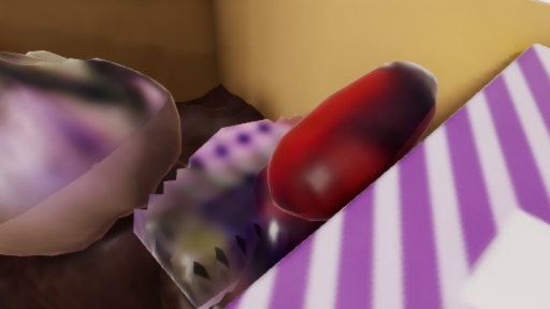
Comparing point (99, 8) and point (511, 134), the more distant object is point (99, 8).
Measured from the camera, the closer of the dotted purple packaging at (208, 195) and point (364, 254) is point (364, 254).
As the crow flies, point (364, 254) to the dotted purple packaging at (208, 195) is 6.7 cm.
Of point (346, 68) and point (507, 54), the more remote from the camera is point (346, 68).
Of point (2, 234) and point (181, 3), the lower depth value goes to point (2, 234).
